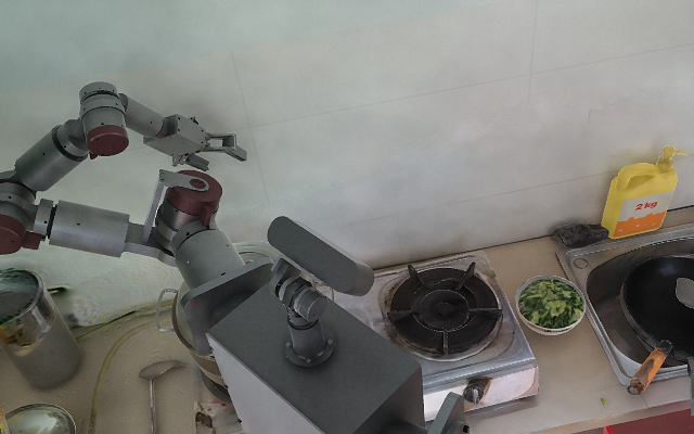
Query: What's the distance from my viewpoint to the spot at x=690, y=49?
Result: 1.62 m
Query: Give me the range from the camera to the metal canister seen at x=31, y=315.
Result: 1.62 m
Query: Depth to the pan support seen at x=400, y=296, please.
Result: 1.72 m
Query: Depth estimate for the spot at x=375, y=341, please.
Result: 1.06 m
